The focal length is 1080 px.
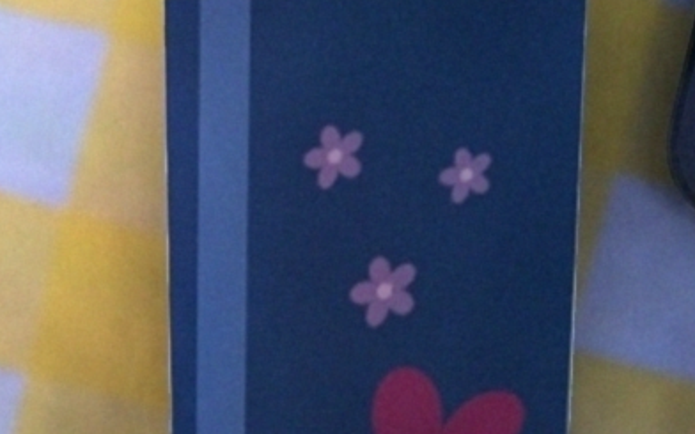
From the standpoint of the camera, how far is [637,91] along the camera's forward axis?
17.0 centimetres

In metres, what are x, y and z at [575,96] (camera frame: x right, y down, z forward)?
(0.028, -0.015, 0.132)

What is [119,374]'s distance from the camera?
172mm

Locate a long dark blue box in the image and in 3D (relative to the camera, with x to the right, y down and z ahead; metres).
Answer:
[291, 217], at (-0.007, 0.000, 0.133)

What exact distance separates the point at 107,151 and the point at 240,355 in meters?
0.05

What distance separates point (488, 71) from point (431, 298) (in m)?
0.03

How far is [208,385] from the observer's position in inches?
5.28

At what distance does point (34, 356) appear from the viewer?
173 mm

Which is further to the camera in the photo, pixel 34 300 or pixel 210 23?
pixel 34 300

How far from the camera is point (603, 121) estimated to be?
0.559ft

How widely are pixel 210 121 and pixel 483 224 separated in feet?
0.12

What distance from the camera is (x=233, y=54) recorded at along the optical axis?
0.13 m

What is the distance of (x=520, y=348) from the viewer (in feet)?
0.44

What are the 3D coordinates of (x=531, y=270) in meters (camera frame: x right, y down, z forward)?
(0.023, 0.007, 0.133)

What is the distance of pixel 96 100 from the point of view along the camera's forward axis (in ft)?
0.56

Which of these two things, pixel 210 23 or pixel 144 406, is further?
pixel 144 406

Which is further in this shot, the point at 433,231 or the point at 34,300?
the point at 34,300
